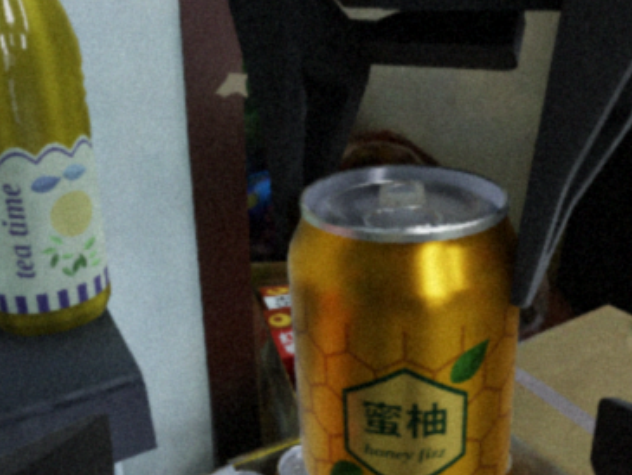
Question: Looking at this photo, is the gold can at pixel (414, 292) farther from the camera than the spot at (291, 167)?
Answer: no

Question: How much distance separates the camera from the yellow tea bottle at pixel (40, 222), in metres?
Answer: Somewhere near 0.288 m.

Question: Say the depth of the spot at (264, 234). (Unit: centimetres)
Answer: Estimated at 128.5 cm.

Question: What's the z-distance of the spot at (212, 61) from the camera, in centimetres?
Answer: Roughly 59.2 cm from the viewpoint.

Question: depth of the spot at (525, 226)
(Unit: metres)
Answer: 0.156 m, roughly.

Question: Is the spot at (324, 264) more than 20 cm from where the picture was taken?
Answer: no

